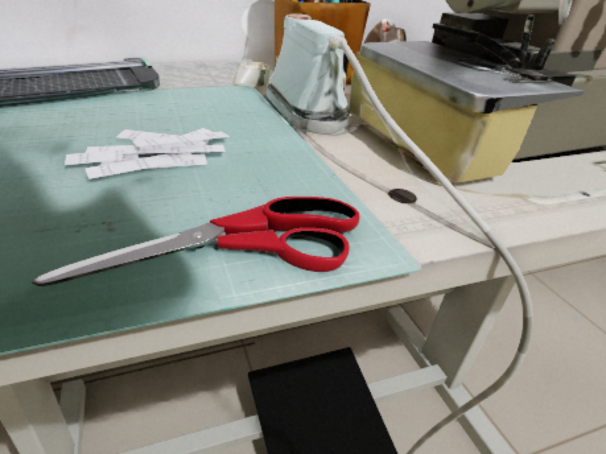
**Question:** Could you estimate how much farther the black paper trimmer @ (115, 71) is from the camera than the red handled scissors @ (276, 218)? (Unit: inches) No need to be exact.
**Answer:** 11 in.

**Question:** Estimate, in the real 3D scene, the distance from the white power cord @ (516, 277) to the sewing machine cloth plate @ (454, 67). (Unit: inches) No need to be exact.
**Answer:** 9 in.

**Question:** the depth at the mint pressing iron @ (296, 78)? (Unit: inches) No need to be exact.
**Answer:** 20 in.

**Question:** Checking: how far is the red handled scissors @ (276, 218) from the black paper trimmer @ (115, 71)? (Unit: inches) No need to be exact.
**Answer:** 18 in.

